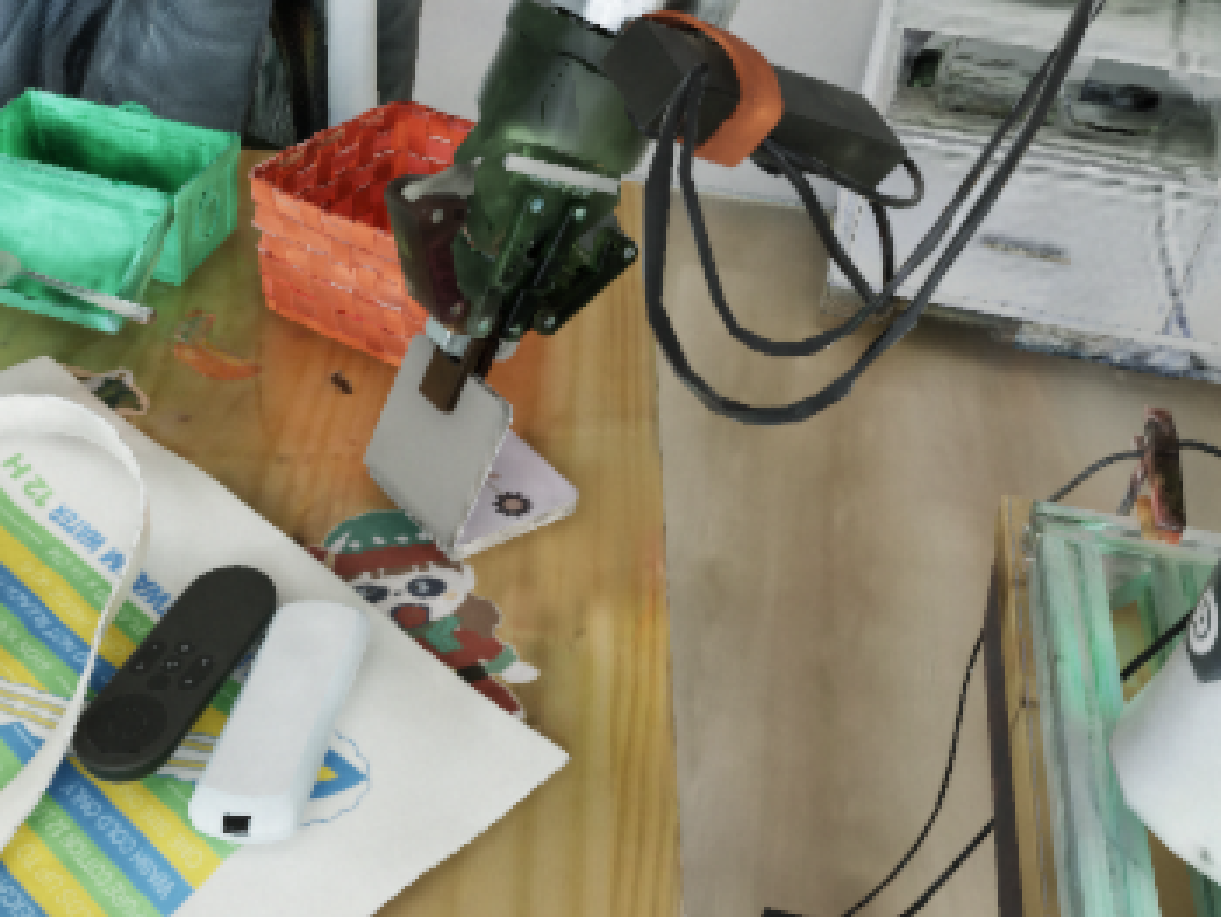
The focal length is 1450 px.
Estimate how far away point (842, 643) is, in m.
1.96
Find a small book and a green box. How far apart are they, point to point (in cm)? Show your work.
Small book: at (465, 510), depth: about 61.8 cm
Green box: at (130, 203), depth: about 77.0 cm
Gap in the image plane: about 23.8 cm
Depth gap = 77.0 - 61.8 = 15.2 cm
Total distance = sqrt(gap in the image plane^2 + depth gap^2) = sqrt(23.8^2 + 15.2^2) = 28.2 cm
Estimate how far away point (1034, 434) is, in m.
2.37
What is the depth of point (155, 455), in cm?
66.5
